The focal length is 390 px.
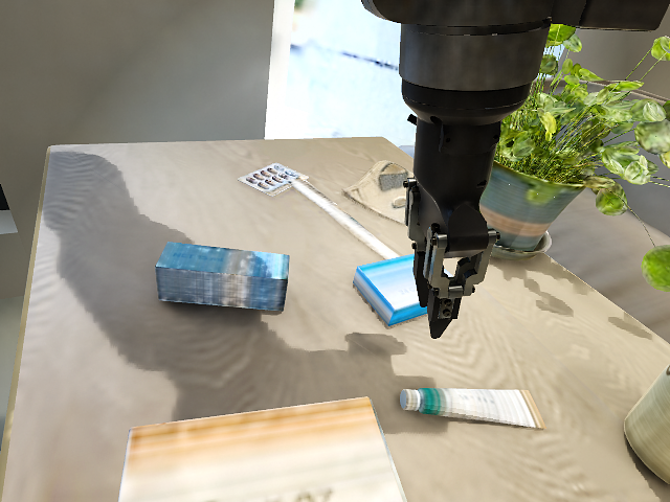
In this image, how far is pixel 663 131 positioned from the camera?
40.3cm

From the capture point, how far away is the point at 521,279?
0.509 meters

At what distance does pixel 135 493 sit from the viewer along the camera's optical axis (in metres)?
0.100

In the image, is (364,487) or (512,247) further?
(512,247)

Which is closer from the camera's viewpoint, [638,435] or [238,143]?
[638,435]

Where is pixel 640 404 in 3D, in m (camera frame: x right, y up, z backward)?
(0.261, -0.131, -0.332)

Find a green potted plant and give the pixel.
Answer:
[526,187]

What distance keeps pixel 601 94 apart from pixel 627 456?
1.077ft

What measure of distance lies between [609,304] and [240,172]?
549 millimetres

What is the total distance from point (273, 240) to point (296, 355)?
17.5 centimetres

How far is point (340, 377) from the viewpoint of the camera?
33.5cm

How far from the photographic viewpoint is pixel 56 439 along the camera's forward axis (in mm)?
255

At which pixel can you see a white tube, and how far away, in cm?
[441, 404], 31.4 cm

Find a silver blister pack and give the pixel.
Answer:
(267, 178)

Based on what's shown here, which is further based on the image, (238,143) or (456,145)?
(238,143)

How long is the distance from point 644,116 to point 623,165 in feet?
0.161

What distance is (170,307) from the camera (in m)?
0.362

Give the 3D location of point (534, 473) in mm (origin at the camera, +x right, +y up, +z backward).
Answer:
(153, -170, -297)

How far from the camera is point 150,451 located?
0.355 ft

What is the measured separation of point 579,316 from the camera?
46.8 centimetres

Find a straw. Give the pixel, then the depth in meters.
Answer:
(358, 231), 0.520 meters
